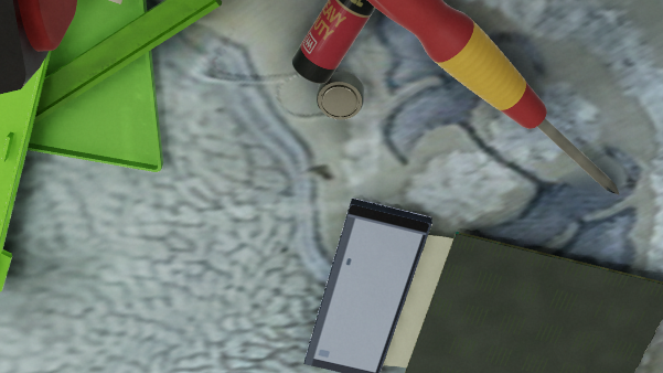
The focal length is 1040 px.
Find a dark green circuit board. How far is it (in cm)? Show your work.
Pixel: (600, 319)
Edges: (327, 280), (641, 359)
Apparent size = sqrt((641 - 327)^2 + (359 - 280)^2) = 324 px
Physical size ≈ 9.4 cm
Depth = focal length * physical size / apparent size = 1040 * 9.4 / 324 = 30.2 cm
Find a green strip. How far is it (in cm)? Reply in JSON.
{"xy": [113, 59], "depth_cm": 24.7}
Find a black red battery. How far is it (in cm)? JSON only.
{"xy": [343, 20], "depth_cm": 23.7}
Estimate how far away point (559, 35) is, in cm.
25.1
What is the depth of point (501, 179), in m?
0.273
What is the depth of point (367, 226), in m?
0.276
